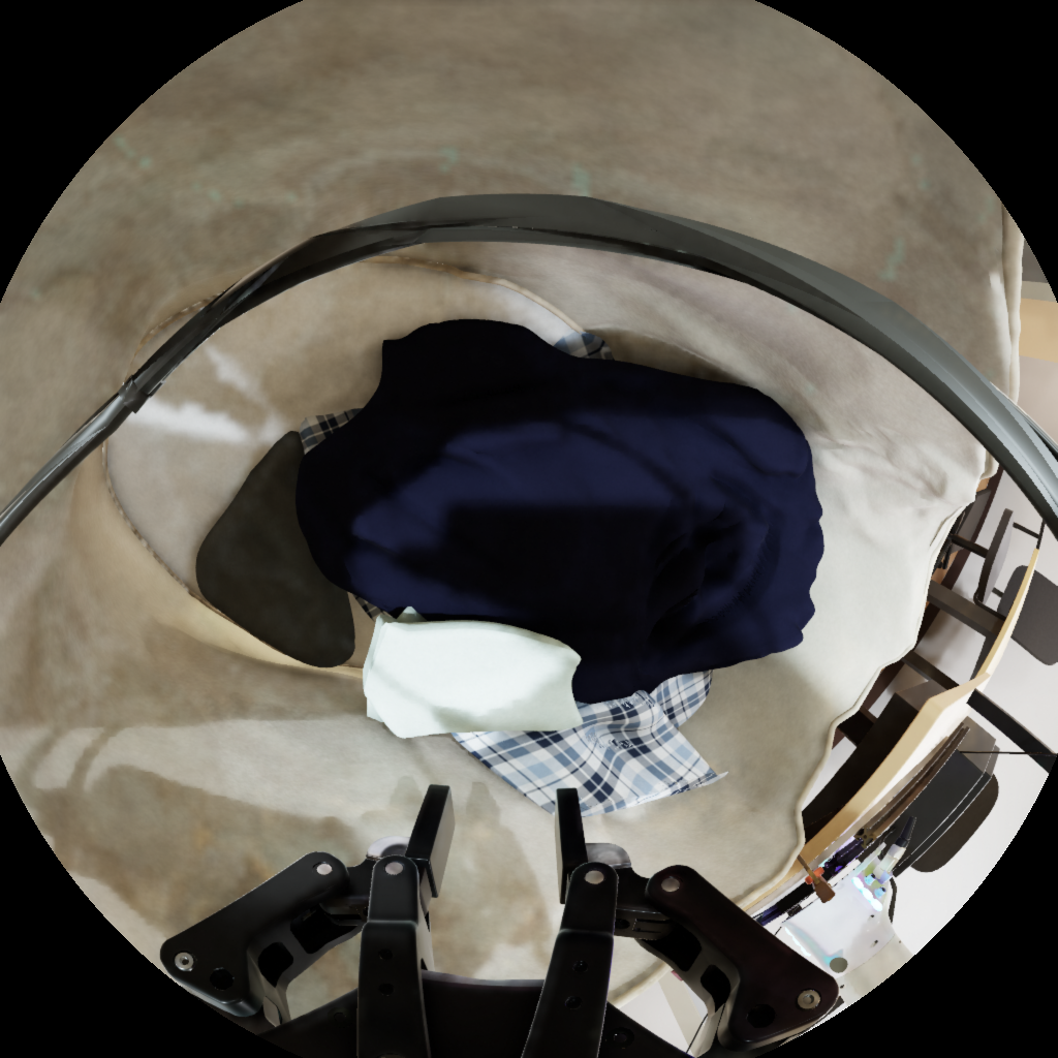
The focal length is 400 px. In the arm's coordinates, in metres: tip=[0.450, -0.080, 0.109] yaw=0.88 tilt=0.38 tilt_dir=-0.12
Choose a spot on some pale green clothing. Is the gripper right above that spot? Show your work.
Pale green clothing: at (528, 671)
Going straight down, the gripper lands at: (481, 697)
Error right in the image ≈ 0.022 m
Error up in the image ≈ 0.012 m
Image right, in the arm's axes = (cos(yaw), sin(yaw)) = (cos(0.88), sin(0.88)) = (0.637, 0.771)
Image up, in the arm's axes = (-sin(yaw), cos(yaw)) = (-0.771, 0.637)
Move = error right × image right + error up × image up = 0.022 × (0.637, 0.771) + 0.012 × (-0.771, 0.637) = (0.005, 0.025) m
Goal = tip + move = (0.450, -0.080) + (0.005, 0.025) = (0.455, -0.055) m
Length of the move = √(0.005² + 0.025²) = 0.025 m
Lined up (within 0.02 m)? 0.025 ≥ 0.02, so no
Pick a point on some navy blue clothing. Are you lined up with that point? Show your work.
Navy blue clothing: at (400, 498)
Going straight down, the gripper lands at: (481, 697)
Error right in the image ≈ -0.031 m
Error up in the image ≈ 0.081 m
Image right, in the arm's axes = (cos(yaw), sin(yaw)) = (cos(0.88), sin(0.88)) = (0.637, 0.771)
Image up, in the arm's axes = (-sin(yaw), cos(yaw)) = (-0.771, 0.637)
Move = error right × image right + error up × image up = -0.031 × (0.637, 0.771) + 0.081 × (-0.771, 0.637) = (-0.082, 0.028) m
Goal = tip + move = (0.450, -0.080) + (-0.082, 0.028) = (0.368, -0.052) m
Length of the move = √((-0.082)² + 0.028²) = 0.087 m
Lined up (within 0.02 m)? 0.087 ≥ 0.02, so no
